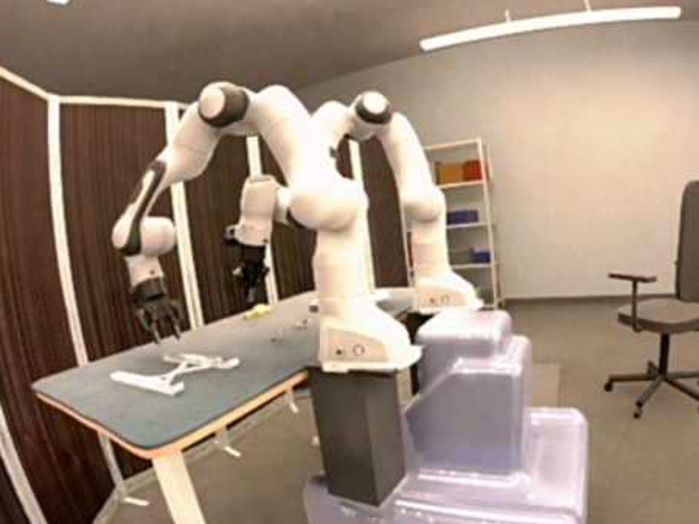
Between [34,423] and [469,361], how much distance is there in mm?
1335

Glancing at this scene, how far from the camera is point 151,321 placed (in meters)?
1.019

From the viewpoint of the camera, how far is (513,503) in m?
0.786

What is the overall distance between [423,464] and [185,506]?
0.620 m

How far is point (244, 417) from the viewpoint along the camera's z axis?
6.953 ft

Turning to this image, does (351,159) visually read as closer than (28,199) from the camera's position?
No

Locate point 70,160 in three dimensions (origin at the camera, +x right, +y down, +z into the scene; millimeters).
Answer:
(-1138, -433, 1442)

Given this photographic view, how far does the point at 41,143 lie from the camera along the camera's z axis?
1.286 m

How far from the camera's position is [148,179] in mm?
915

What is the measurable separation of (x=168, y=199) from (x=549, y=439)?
5.903 ft

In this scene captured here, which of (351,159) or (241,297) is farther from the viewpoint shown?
(351,159)

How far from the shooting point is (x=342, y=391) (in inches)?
32.99

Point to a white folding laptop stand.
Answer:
[156, 384]

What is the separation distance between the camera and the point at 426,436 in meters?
0.962

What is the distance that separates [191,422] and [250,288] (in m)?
0.554

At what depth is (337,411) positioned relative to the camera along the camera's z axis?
85.2 centimetres

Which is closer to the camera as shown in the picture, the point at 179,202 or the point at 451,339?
the point at 451,339

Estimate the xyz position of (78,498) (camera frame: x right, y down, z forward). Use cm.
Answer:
(-99.5, 83.2, 114.0)
